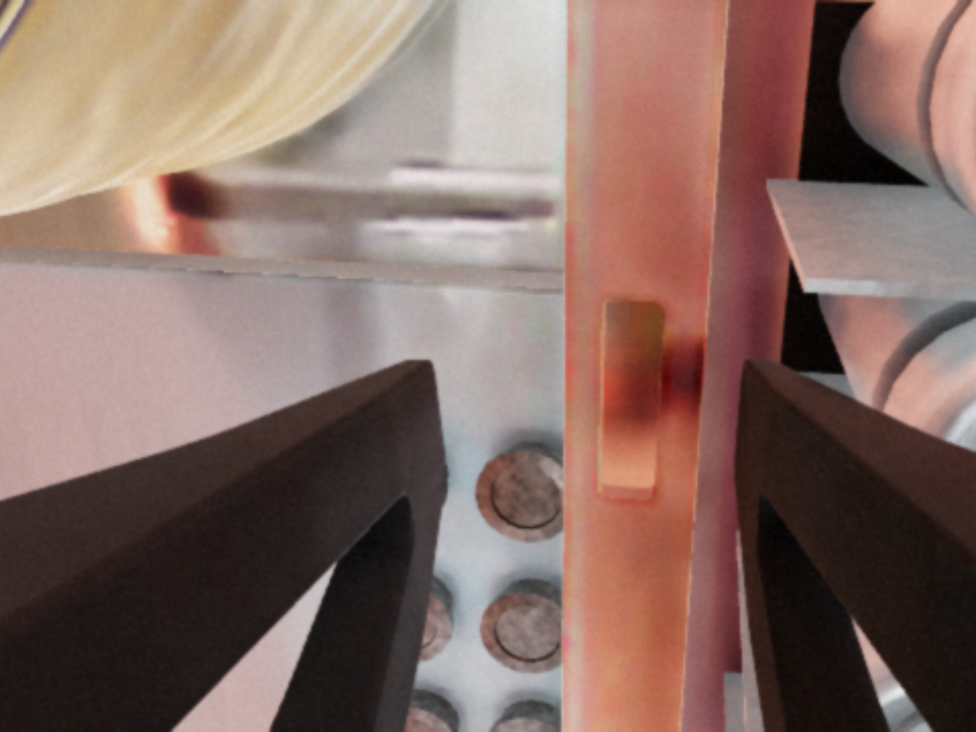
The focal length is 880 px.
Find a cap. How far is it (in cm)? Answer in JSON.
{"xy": [533, 621], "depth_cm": 21.5}
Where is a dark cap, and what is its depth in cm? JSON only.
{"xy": [511, 486], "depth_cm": 20.3}
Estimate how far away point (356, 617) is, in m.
0.07
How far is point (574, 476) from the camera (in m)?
0.09
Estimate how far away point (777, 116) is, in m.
0.17
